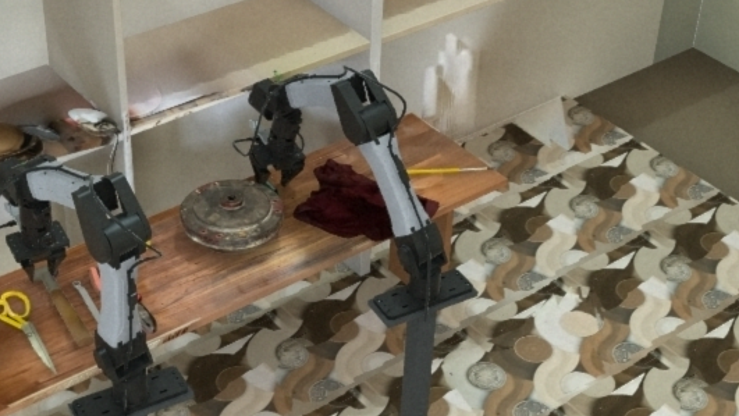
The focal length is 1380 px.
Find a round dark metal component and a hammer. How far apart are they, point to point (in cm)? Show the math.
Round dark metal component: pixel (209, 213), depth ≈ 281.4 cm
Hammer: pixel (68, 310), depth ≈ 263.9 cm
Difference in the image plane ≈ 30.6 cm
Depth difference = 281.4 - 263.9 = 17.5 cm
Total distance = sqrt(difference in the image plane^2 + depth difference^2) = sqrt(30.6^2 + 17.5^2) = 35.3 cm
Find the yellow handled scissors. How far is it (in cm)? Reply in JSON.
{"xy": [35, 336], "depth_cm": 260.7}
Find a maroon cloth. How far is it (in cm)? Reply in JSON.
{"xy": [337, 195], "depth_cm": 300.7}
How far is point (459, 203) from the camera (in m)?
3.03
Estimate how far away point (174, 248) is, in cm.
285.0
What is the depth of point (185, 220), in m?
2.81
